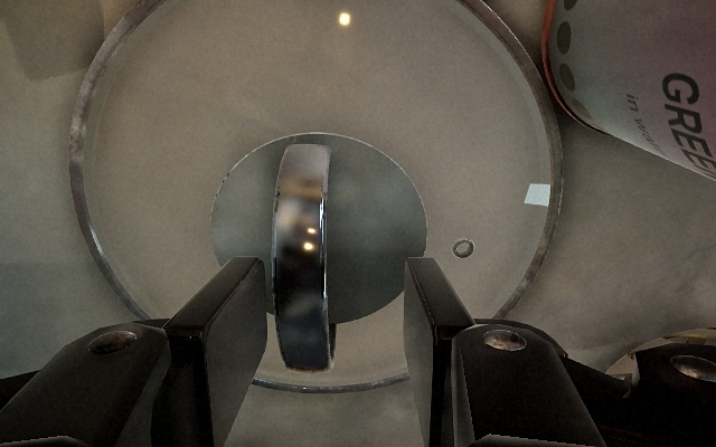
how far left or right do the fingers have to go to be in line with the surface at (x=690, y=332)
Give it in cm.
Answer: right 14.3 centimeters
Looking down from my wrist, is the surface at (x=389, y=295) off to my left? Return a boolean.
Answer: false
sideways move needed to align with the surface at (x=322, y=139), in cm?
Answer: left 0.5 centimeters
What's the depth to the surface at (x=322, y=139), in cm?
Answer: 12.5 centimeters
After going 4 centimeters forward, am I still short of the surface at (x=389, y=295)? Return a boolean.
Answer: true
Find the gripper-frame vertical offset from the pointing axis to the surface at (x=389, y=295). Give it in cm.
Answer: down 1.9 centimeters
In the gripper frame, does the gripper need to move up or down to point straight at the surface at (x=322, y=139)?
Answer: up
